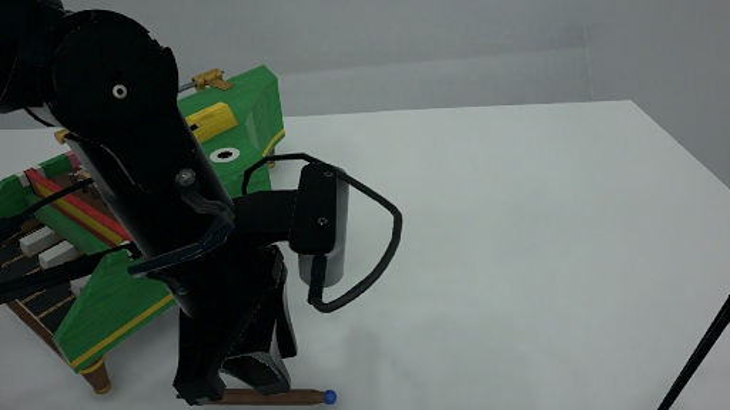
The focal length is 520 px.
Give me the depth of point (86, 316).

About 356mm.

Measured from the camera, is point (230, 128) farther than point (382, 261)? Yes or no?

Yes.

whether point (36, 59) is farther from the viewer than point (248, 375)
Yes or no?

No.

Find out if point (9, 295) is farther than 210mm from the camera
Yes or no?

Yes.

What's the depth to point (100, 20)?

About 225mm.

